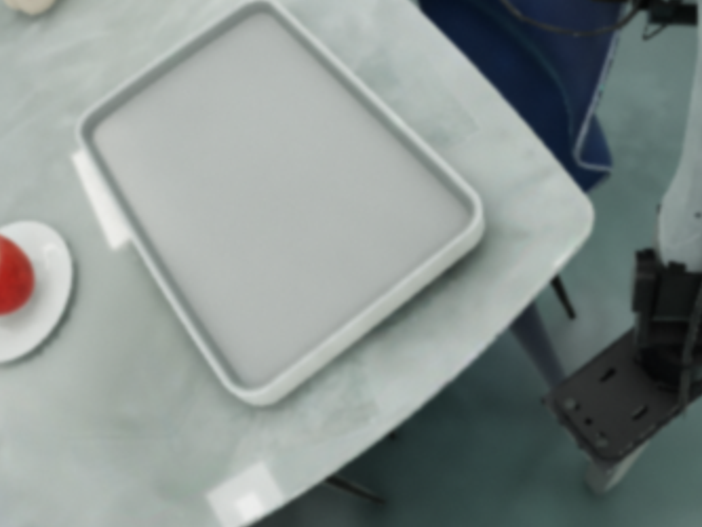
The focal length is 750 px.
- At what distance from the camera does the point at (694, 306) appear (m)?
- 0.447 m
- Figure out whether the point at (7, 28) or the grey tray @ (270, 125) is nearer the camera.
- The grey tray @ (270, 125)
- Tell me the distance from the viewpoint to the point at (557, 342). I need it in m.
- 1.327 m
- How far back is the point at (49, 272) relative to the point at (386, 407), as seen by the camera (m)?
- 0.122 m
